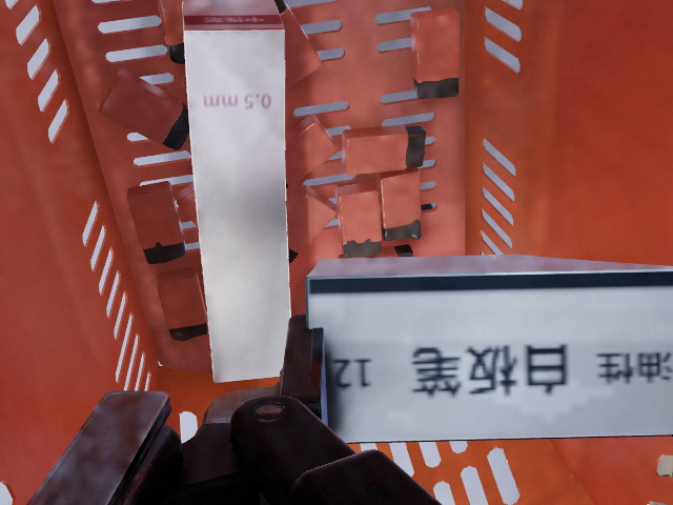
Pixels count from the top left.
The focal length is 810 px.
point (107, 439) z-depth (meters): 0.105
point (182, 489) camera depth (meters): 0.110
greater camera distance (point (489, 387), the red block at (403, 200)): red block at (403, 200)
line length point (182, 489) to the red block at (403, 200) (meters): 0.339
more distant of point (0, 318) / point (482, 439): point (0, 318)
point (405, 433) depth from viewpoint (meters): 0.150
estimated depth of point (361, 316) (meters): 0.150
Euclidean distance point (361, 316) to point (405, 433) (meters): 0.023
